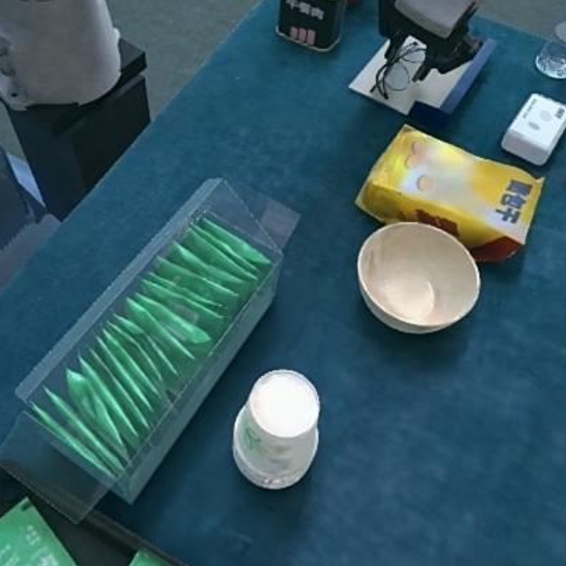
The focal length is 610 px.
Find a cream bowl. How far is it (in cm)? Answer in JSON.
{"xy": [407, 259], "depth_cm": 65.1}
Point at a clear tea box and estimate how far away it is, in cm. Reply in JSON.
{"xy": [123, 379], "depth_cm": 46.0}
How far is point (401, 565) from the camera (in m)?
0.504
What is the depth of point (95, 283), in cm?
64.8
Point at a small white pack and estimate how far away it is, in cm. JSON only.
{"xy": [537, 146], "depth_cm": 72.3}
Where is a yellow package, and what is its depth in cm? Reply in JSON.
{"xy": [426, 190], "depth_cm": 64.3}
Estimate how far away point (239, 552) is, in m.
0.508
